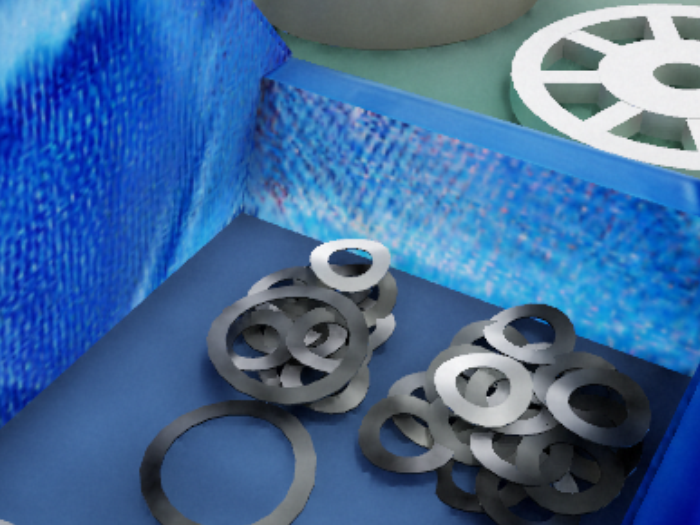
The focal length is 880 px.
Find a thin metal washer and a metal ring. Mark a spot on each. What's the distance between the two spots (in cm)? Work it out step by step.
Thin metal washer: at (451, 395), depth: about 12.9 cm
Metal ring: at (299, 500), depth: about 12.4 cm
Gap in the image plane: about 2.6 cm
Depth gap = 12.9 - 12.4 = 0.5 cm
Distance = sqrt(gap in the image plane^2 + depth gap^2) = sqrt(2.6^2 + 0.5^2) = 2.6 cm
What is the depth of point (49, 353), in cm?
14.6
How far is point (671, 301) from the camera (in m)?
0.13
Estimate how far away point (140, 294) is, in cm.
16.1
